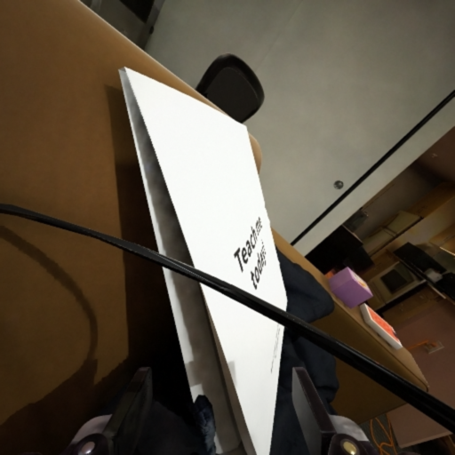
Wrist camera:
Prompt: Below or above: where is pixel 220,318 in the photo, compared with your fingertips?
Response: In the photo, pixel 220,318 is above the fingertips.

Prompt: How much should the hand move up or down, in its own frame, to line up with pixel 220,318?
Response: For the arm to point straight at pixel 220,318, its up/down shift in gripper coordinates is 1.2 inches up.

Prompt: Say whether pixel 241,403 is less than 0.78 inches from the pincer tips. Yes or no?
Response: no

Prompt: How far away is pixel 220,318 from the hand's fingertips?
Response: Distance is 1.2 inches.

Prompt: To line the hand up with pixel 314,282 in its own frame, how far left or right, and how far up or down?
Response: It's 7.1 inches right and 1.3 inches down in the gripper's frame.

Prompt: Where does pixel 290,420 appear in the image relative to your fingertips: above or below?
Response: Pixel 290,420 appears below the fingertips in the image.

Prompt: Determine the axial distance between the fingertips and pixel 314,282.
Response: Something like 11.1 inches.

